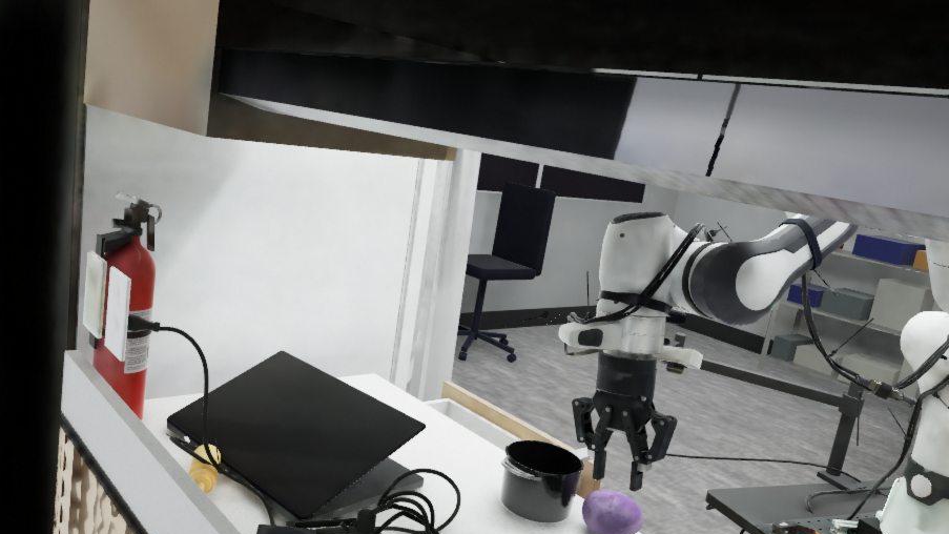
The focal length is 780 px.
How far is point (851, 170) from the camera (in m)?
0.323
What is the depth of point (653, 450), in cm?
97.6
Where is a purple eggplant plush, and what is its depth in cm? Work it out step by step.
Position in the image: (607, 512)
Edge pixels: (593, 532), (628, 497)
Apparent size = √((628 - 593)² + (532 - 497)²) = 49 px
True size ≈ 7.0 cm
Distance = focal length · true size / apparent size = 780 · 7.0 / 49 = 111.4 cm
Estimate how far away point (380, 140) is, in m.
0.957
